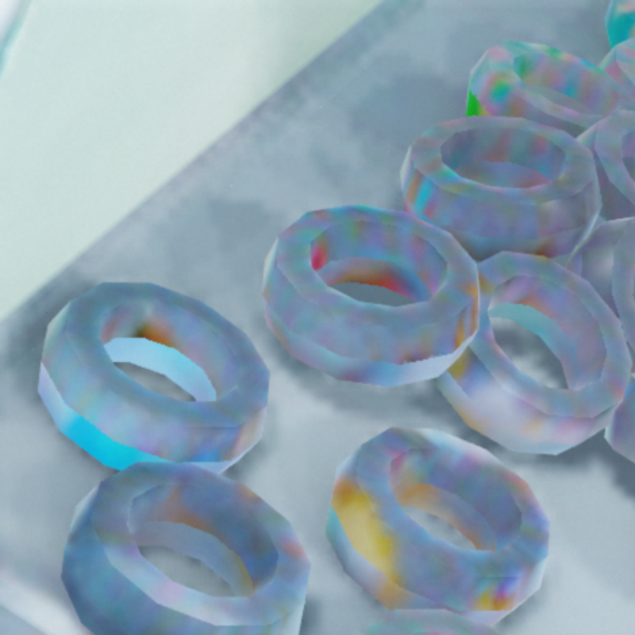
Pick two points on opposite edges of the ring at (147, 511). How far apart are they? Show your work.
Physical size ≈ 3.3 cm
Opposite edges: (69, 529), (302, 615)
Size in pixels = √((302 − 69)² + (615 − 529)²) = 248 px
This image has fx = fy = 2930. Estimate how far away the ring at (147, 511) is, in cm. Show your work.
Depth = focal length × physical size ÷ size in pixels = 2930 × 3.3 ÷ 248 = 39.0 cm
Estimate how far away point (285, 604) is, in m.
0.396
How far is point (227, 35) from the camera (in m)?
0.453
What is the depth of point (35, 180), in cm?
39.8
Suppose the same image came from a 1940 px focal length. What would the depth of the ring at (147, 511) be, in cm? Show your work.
Depth = focal length × physical size ÷ size in pixels = 1940 × 3.3 ÷ 248 = 25.8 cm
